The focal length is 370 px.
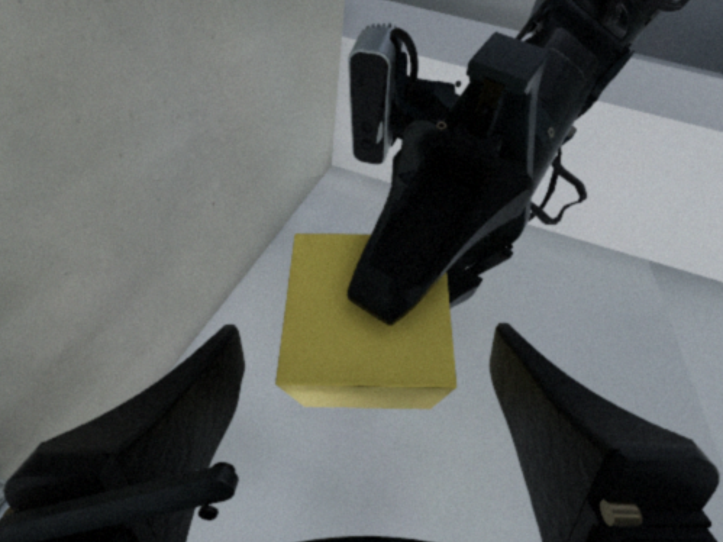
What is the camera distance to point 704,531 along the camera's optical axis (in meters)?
0.080

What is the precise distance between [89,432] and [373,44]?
184 millimetres

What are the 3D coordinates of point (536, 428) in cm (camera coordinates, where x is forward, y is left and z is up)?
(10.8, -5.1, -4.5)

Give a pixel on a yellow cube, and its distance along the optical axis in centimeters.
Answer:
(325, 361), 12.6 centimeters

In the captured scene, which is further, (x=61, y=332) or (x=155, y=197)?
(x=155, y=197)

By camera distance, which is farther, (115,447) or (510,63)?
(510,63)

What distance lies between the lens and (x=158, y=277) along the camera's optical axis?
1.643ft

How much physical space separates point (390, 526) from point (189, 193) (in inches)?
21.38

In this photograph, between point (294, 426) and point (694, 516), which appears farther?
point (294, 426)

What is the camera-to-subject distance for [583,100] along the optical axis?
209 millimetres

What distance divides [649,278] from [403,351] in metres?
1.066

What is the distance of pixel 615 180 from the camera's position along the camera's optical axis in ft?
2.840

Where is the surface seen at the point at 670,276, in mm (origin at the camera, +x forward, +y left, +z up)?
(939, -790, -10)

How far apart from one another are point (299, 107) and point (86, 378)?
1.901ft

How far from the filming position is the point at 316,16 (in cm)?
68.4

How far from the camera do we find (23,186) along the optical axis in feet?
0.990

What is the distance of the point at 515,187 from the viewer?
0.422 feet

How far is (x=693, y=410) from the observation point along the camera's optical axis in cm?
67.9
